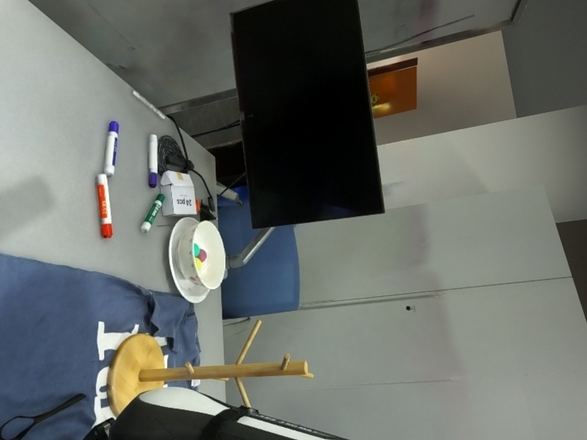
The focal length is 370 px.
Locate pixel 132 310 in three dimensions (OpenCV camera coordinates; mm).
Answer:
(-328, 184, 746)

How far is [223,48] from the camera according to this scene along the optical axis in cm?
156.4

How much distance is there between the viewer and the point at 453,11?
1491mm

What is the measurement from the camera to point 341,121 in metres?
0.991

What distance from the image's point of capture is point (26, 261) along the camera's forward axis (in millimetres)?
536

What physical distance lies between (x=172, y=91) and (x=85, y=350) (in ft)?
4.877

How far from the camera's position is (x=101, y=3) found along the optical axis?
4.231 feet

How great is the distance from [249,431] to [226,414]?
0.029 m

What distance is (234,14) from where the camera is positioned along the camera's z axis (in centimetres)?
109.9

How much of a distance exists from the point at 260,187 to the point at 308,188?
13.9cm

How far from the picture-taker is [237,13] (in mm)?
1096

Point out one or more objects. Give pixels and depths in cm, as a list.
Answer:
- white marker (152, 170): 87.1 cm
- red marker (100, 189): 69.8 cm
- white bowl (207, 232): 101.5 cm
- small white box (178, 199): 92.9 cm
- wooden stand (144, 366): 73.8 cm

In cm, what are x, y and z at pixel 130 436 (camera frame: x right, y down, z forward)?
(-13.7, 18.2, 30.7)

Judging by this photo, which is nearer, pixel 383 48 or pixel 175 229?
pixel 175 229

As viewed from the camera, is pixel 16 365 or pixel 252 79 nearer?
pixel 16 365

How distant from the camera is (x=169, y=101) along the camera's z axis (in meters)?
1.891

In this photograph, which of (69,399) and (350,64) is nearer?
(69,399)

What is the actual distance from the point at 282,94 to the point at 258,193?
0.936 ft
